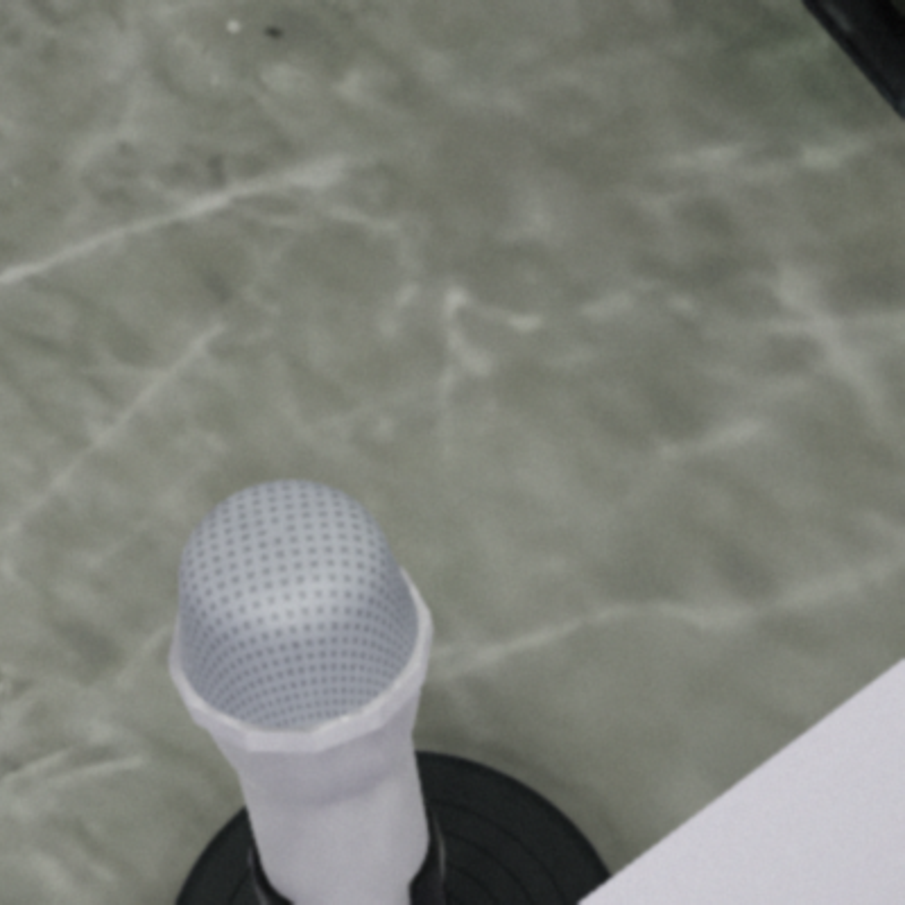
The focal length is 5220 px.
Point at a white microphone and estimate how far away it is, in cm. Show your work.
Pixel: (279, 668)
Opposite edges: (178, 688), (418, 695)
Apparent span = √((418 − 178)² + (695 − 688)²) = 240 px
True span ≈ 4.6 cm
Distance = focal length × true span ÷ apparent span = 5220 × 4.6 ÷ 240 = 100.0 cm
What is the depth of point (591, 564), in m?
1.287
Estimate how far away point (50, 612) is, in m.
1.297
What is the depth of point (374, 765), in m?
1.005
